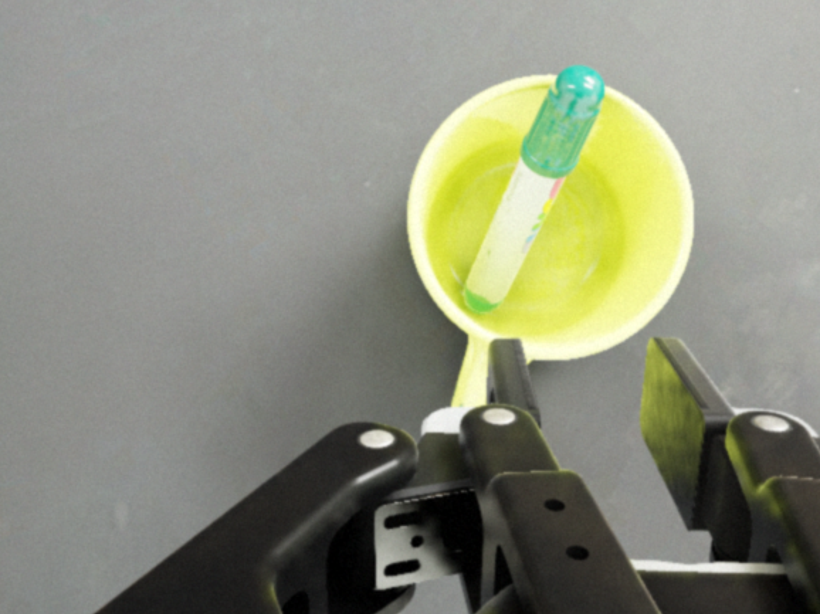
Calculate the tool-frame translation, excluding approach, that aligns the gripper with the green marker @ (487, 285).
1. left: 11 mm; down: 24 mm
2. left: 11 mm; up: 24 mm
1. left: 11 mm; down: 24 mm
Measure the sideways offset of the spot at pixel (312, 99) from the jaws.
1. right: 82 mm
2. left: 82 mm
2. left: 82 mm
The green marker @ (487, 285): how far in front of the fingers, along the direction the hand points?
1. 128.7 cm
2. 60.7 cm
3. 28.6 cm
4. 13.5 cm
4. 13.5 cm
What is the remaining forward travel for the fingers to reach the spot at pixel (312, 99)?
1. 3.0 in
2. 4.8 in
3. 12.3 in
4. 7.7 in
4. 7.7 in
